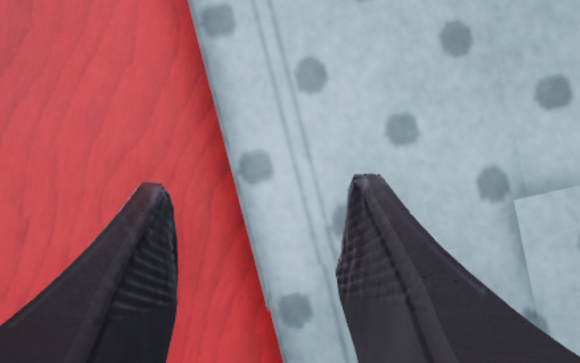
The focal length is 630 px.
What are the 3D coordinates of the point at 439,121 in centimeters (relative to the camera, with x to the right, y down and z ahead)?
(3.6, -1.4, 15.3)

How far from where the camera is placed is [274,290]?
5.89 inches

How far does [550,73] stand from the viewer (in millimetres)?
152

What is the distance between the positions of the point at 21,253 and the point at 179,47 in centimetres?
6.5

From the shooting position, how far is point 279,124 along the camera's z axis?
5.93 inches

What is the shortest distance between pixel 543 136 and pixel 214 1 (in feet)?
0.277

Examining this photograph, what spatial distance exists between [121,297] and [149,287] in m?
0.014

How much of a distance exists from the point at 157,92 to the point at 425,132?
6.7 cm

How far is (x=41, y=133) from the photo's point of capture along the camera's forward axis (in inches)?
6.12

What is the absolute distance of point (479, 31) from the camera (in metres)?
0.154

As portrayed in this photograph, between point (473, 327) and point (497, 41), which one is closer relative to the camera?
point (473, 327)

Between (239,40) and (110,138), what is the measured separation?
4.0 centimetres

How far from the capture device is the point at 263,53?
15.1cm

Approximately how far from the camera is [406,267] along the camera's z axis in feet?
0.256

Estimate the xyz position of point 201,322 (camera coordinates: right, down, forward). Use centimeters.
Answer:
(-2.2, 3.5, 15.8)

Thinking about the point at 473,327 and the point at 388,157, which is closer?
the point at 473,327

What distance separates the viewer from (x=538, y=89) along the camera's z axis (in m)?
0.152

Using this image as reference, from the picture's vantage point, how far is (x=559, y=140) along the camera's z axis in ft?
0.497

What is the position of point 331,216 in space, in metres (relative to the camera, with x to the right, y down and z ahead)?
(0.010, 0.008, 0.151)
